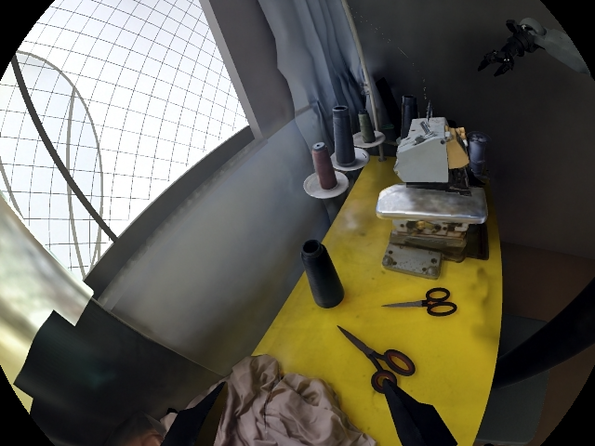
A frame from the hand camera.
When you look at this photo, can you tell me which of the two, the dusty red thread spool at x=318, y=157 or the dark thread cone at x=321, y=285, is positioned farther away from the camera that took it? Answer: the dusty red thread spool
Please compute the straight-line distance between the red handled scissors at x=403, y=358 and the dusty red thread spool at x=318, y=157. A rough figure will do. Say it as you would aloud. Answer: forty-eight centimetres
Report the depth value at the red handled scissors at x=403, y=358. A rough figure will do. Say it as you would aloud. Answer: thirty-four centimetres
